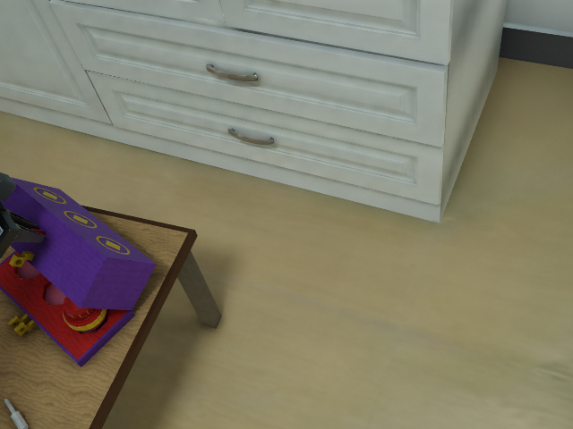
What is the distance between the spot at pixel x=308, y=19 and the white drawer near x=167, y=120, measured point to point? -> 52 cm.
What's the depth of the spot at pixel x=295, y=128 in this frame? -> 134 cm.
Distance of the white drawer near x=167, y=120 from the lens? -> 151 cm.
